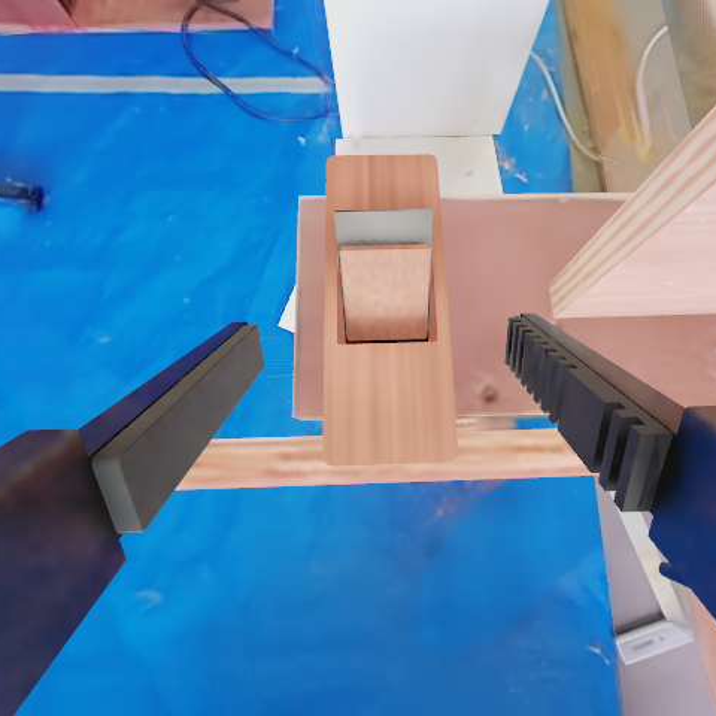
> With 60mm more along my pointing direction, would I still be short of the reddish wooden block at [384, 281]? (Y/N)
N
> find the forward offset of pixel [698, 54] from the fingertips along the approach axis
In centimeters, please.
27.8cm
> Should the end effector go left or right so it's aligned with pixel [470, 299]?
right
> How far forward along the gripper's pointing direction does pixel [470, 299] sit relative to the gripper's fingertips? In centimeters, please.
6.1cm
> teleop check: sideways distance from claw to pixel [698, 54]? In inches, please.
right by 10.1in
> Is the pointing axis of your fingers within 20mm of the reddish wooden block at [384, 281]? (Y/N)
Y
